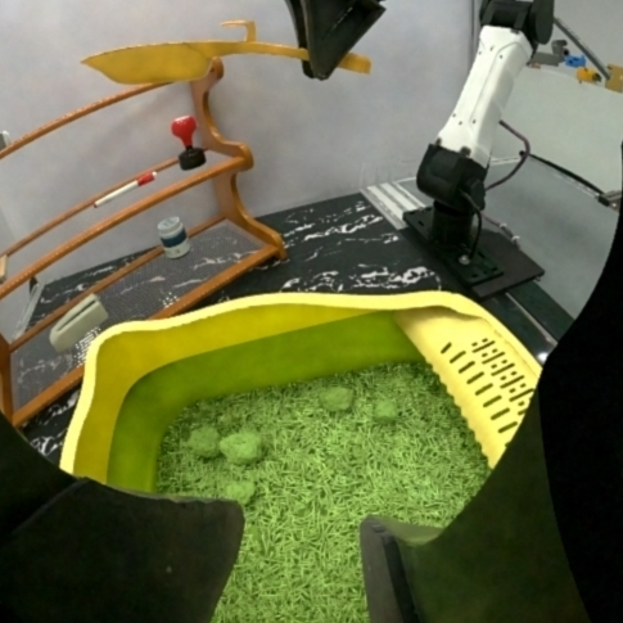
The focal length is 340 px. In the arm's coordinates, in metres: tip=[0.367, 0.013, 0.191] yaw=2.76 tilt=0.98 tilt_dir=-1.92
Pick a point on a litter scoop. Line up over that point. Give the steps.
Litter scoop: pixel (166, 59)
Going straight down, the gripper lands at: (346, 548)
Gap right in the picture ≈ -0.105 m
Gap up in the picture ≈ 0.202 m
Picture right, in the arm's axes = (cos(yaw), sin(yaw)) = (cos(2.76), sin(2.76)) = (-0.928, 0.372)
Picture up, in the arm's axes = (-sin(yaw), cos(yaw)) = (-0.372, -0.928)
Move = gap right * picture right + gap up * picture up = -0.105 * (-0.928, 0.372) + 0.202 * (-0.372, -0.928) = (0.022, -0.227) m
New position = tip + move = (0.367, 0.013) + (0.022, -0.227) = (0.389, -0.214) m
Distance to move = sqrt(0.022^2 + (-0.227)^2) = 0.228 m
Lined up to begin with (within 0.02 m)? 0.228 >= 0.02, so no
